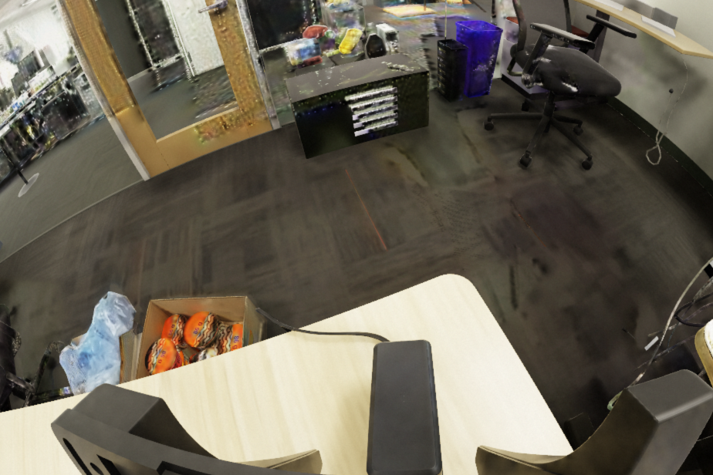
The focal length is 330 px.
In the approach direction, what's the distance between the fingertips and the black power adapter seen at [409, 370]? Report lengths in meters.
0.025 meters
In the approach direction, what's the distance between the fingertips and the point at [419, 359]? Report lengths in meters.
0.030 meters
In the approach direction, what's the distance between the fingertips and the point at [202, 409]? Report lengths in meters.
0.050 meters
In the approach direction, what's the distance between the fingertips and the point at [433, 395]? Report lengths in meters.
0.011 meters
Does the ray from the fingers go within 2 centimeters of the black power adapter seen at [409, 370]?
no
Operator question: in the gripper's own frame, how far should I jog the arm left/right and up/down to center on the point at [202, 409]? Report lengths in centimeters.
left: 13.9 centimeters, down: 3.3 centimeters
